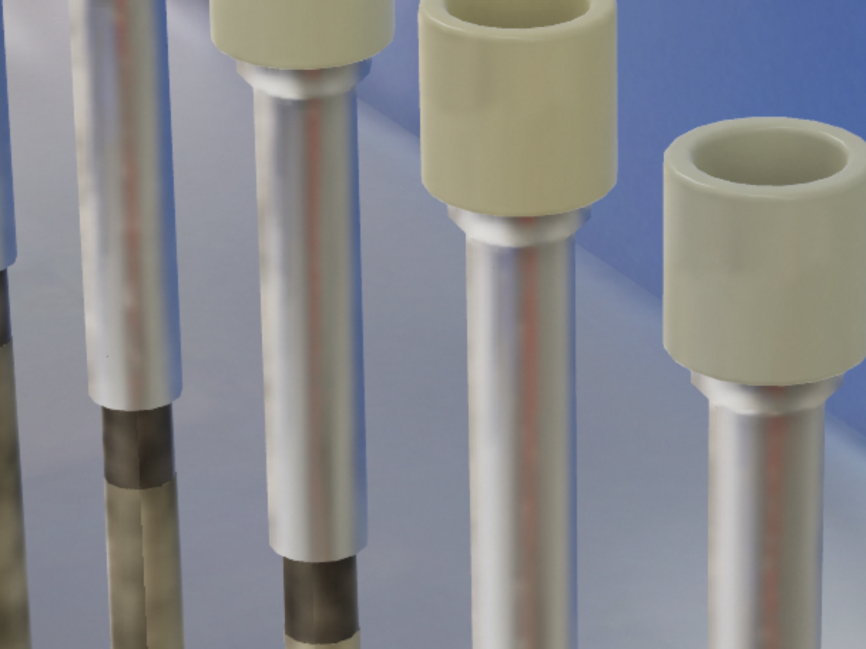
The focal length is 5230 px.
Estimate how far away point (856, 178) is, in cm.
51.9
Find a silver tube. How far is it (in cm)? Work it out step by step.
Position in the image: (138, 143)
Opposite edges: (79, 206), (174, 202)
Size in the image = √((174 - 79)² + (206 - 202)²) = 95 px
Real size ≈ 1.2 cm
Distance = focal length × real size / size in the image = 5230 × 1.2 / 95 = 66.1 cm
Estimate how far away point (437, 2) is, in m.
0.56
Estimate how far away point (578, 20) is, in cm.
55.8
